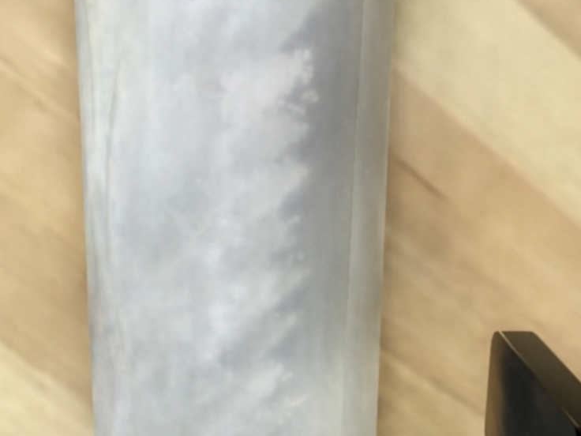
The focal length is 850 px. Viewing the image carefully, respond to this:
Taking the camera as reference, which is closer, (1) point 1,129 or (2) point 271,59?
(2) point 271,59

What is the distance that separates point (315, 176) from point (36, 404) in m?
0.104

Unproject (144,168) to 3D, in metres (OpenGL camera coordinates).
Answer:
(-0.023, 0.008, -0.134)

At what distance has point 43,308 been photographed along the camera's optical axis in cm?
19.4

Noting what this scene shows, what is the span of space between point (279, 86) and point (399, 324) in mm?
87

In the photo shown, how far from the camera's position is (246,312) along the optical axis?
0.453 feet

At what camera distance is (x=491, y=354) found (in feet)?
0.457

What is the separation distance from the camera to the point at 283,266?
138 millimetres

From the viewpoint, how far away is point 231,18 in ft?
0.414

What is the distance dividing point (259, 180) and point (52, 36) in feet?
0.238

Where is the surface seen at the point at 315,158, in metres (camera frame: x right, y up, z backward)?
(0.004, 0.009, -0.135)

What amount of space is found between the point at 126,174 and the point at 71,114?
0.175ft

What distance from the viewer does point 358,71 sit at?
0.137m

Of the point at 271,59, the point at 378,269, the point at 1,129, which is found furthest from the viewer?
the point at 1,129

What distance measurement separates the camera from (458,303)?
0.199 metres

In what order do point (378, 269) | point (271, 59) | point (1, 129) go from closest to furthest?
point (271, 59) < point (378, 269) < point (1, 129)

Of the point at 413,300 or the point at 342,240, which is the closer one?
the point at 342,240

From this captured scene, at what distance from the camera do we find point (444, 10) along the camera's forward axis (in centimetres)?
18.2

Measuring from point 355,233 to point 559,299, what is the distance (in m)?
0.077

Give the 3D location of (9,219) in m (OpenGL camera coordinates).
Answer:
(-0.063, 0.000, -0.188)

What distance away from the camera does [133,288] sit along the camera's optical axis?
141mm

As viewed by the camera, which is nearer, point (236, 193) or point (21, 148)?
point (236, 193)
